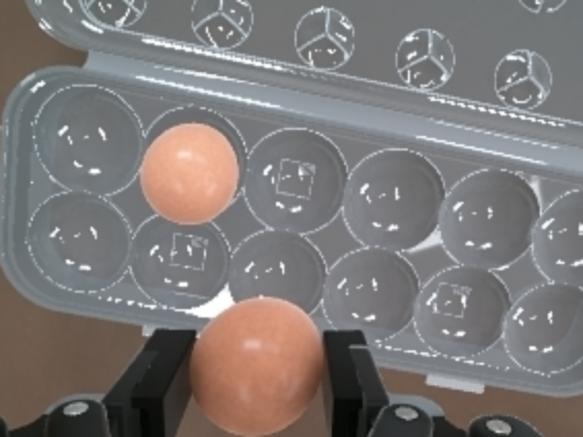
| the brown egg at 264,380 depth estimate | 13 cm. |
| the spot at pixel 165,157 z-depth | 19 cm. |
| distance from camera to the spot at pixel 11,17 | 24 cm. |
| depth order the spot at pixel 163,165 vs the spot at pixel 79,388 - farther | The spot at pixel 79,388. |
